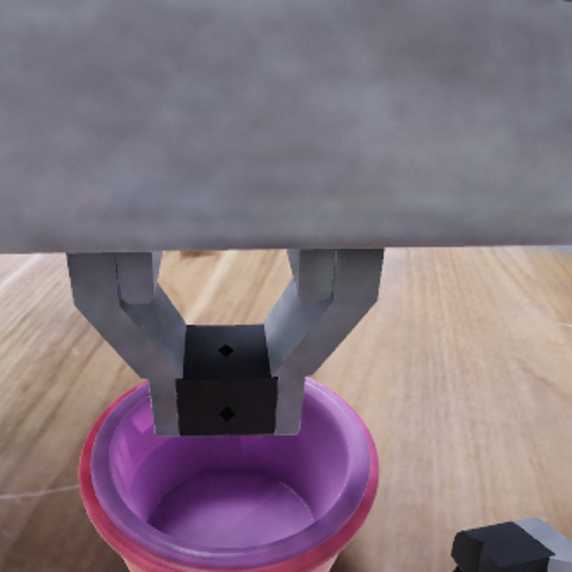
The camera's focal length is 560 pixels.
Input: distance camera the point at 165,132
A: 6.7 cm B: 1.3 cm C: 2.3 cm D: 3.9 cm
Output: A
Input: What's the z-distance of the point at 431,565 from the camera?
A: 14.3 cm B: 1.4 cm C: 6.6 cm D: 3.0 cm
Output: A
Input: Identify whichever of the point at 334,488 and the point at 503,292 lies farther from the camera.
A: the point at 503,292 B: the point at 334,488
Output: A
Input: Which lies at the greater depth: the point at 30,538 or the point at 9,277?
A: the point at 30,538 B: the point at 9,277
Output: B
